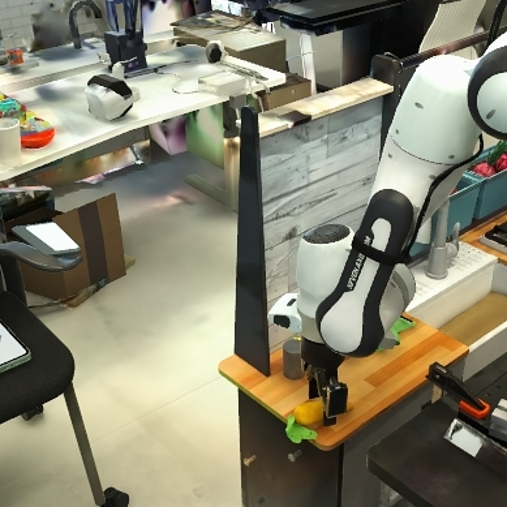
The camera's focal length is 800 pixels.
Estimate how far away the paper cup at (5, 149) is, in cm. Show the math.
Real span ≈ 13.5 cm
Edges: (3, 118), (7, 167)
Apparent span = √((7 - 3)² + (167 - 118)²) = 49 px
Distance from the camera = focal length × real span / apparent span = 800 × 13.5 / 49 = 220.4 cm
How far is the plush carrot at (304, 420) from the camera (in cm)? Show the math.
Real span ≈ 5.9 cm
Edges: (304, 402), (304, 438)
Apparent span = 438 - 402 = 36 px
Distance from the camera = focal length × real span / apparent span = 800 × 5.9 / 36 = 131.1 cm
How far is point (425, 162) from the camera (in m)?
0.98
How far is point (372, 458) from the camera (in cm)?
110.1
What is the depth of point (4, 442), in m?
2.12
